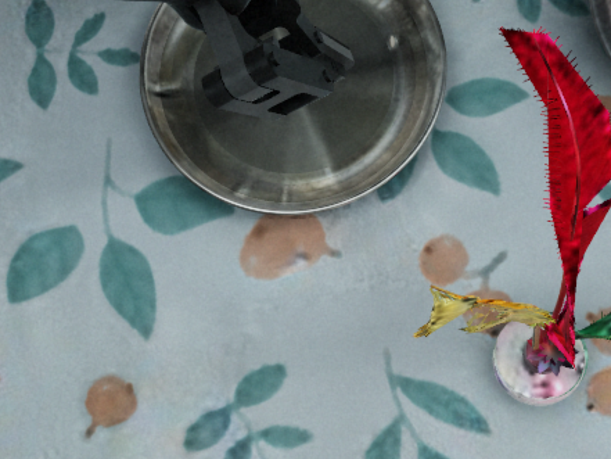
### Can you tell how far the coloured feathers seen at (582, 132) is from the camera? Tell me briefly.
Around 35 centimetres.

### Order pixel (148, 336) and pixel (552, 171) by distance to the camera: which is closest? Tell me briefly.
It's pixel (552, 171).

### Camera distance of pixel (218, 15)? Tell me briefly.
It's roughly 38 centimetres from the lens.

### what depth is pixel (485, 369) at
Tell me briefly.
Estimated at 50 centimetres.

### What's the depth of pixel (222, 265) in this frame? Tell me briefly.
Maybe 51 centimetres.

